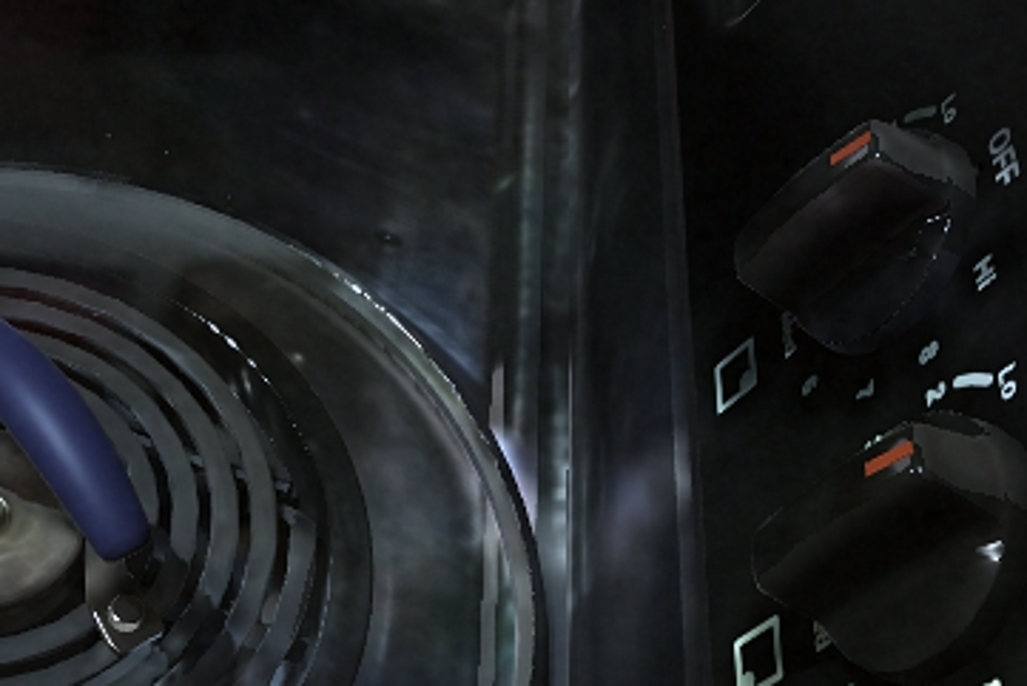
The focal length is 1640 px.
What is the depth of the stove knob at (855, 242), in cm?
34.6
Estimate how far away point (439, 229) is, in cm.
62.2
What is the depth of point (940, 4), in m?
0.364
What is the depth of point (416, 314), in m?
0.592
